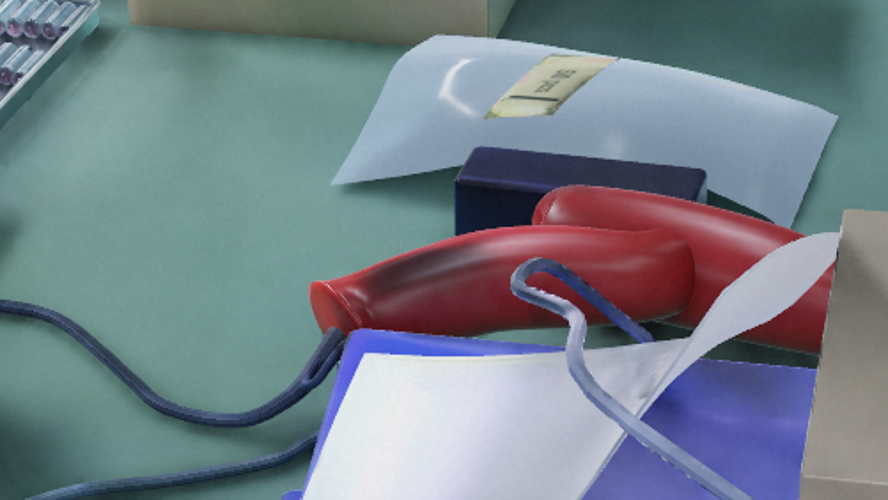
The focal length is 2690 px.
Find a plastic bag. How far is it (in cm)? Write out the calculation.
Location: (449, 109)
Edges: (374, 108), (822, 150)
Size in the image = √((822 - 374)² + (150 - 108)²) = 450 px
Real size ≈ 28.8 cm
Distance from the camera = focal length · real size / size in the image = 2690 · 28.8 / 450 = 172.2 cm
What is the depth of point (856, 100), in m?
1.790
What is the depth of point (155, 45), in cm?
190.0
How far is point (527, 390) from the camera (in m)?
1.310
